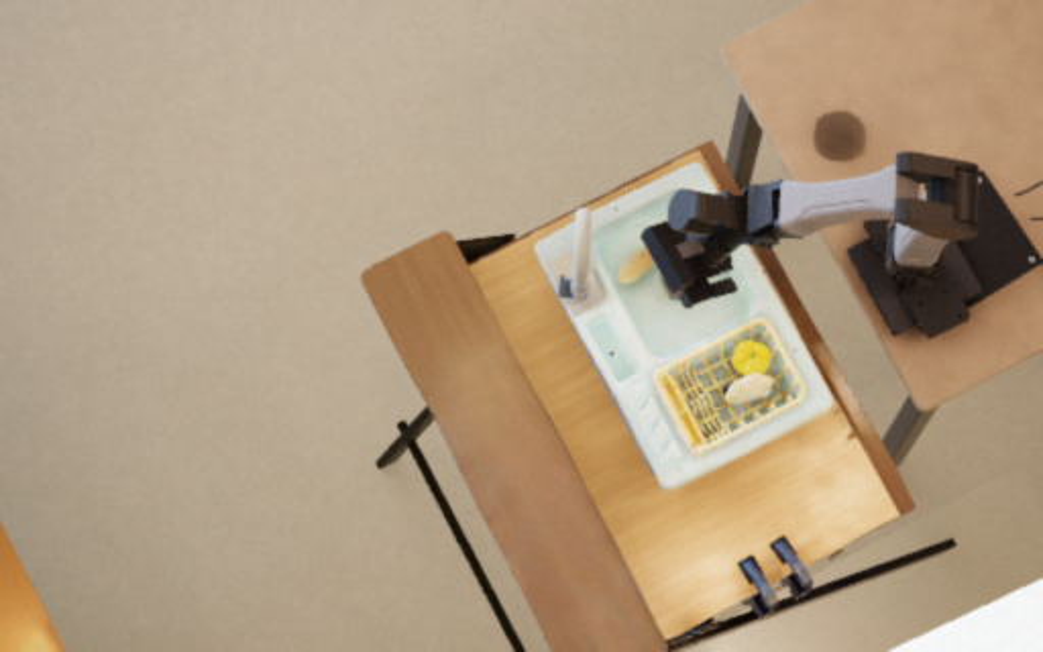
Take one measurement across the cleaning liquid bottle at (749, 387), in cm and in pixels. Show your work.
Physical span ≈ 6.5 cm
Opposite edges: (725, 393), (771, 382)
Span in the image = sqrt((771 - 725)^2 + (393 - 382)^2) = 47 px
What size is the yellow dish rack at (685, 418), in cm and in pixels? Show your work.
Physical span ≈ 18.2 cm
Opposite edges: (670, 417), (788, 355)
Span in the image = sqrt((788 - 670)^2 + (417 - 355)^2) = 133 px
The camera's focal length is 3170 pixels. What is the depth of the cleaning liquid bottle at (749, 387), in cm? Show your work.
Depth = focal length * physical span / span in the image = 3170 * 6.5 / 47 = 438.4 cm
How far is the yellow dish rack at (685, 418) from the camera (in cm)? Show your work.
Depth = focal length * physical span / span in the image = 3170 * 18.2 / 133 = 433.8 cm
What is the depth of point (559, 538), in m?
4.26
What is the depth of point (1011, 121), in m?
4.50
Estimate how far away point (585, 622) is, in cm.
423.6
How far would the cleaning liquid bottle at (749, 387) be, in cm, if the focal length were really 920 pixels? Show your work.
Depth = focal length * physical span / span in the image = 920 * 6.5 / 47 = 127.2 cm
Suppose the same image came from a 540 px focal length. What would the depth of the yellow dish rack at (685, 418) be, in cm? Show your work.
Depth = focal length * physical span / span in the image = 540 * 18.2 / 133 = 73.9 cm
